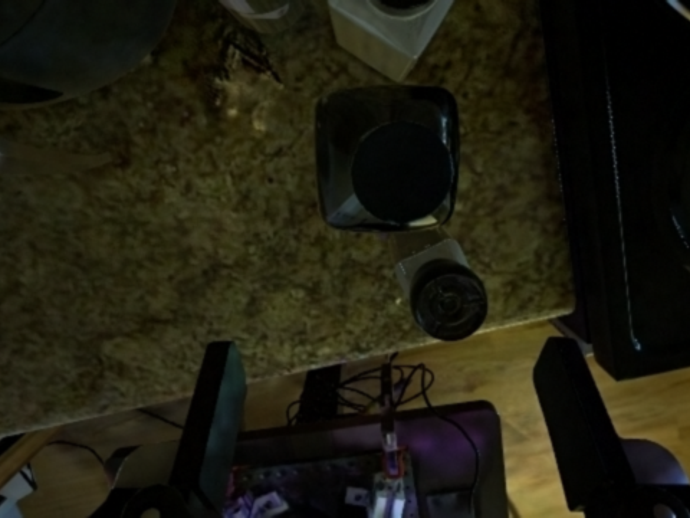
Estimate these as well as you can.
How far back is the spot at (651,420) relative to the spot at (107,105), as seen by the camera?
[A] 56.6 cm
[B] 109.6 cm
-> B
What's the camera's distance to the jar @ (404,45)?
[A] 29.2 cm
[B] 59.1 cm
-> A
At what distance from the camera does the air fryer @ (17,75) appear?
[A] 248.2 cm
[B] 30.2 cm
[C] 61.0 cm
[D] 123.0 cm
-> B
From the camera, how far is the spot at (305,245)?
[A] 245.4 cm
[B] 140.6 cm
[C] 80.6 cm
[D] 46.2 cm
-> D
